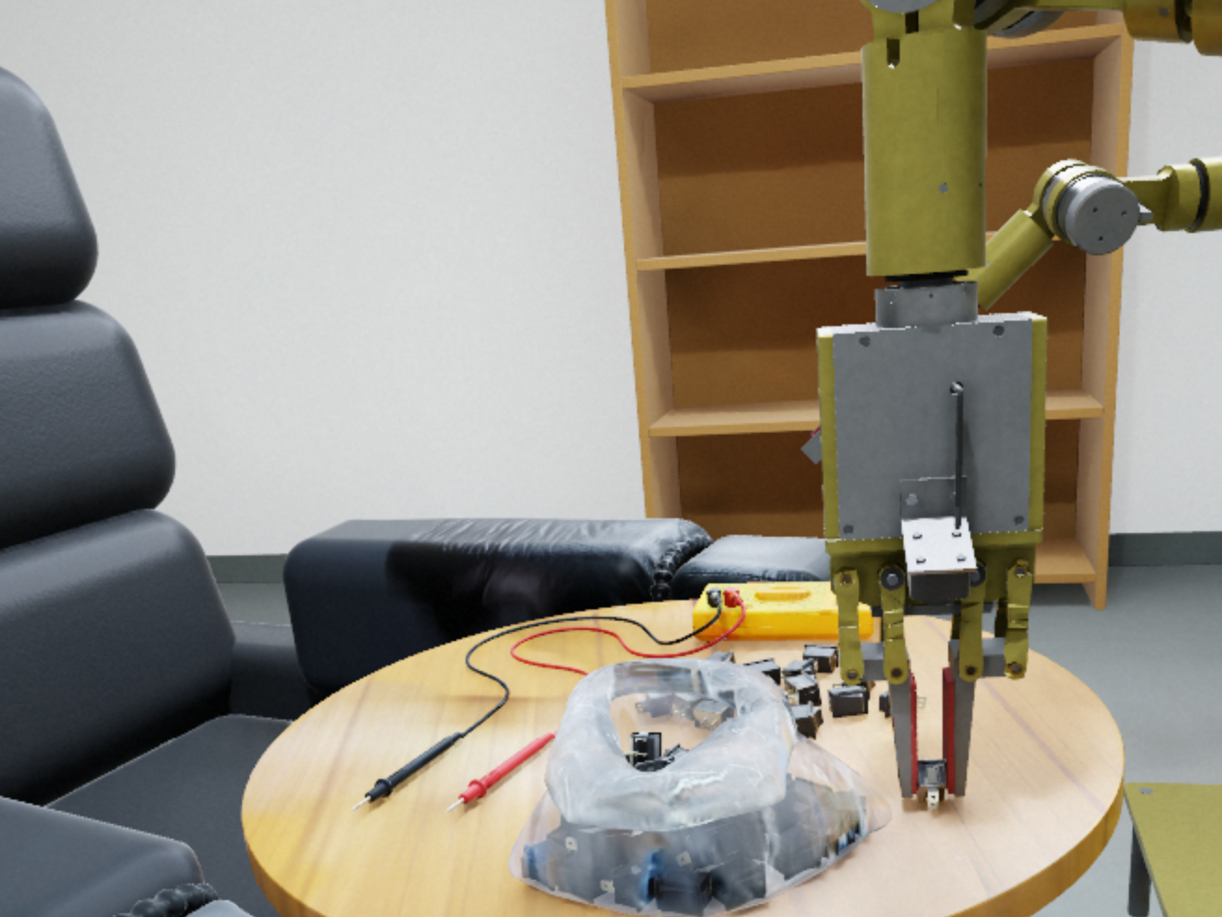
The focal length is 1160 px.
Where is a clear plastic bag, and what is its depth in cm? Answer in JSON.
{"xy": [733, 813], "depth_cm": 45.4}
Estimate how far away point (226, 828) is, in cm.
90.1
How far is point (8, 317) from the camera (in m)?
1.040
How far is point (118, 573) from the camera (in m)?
1.073
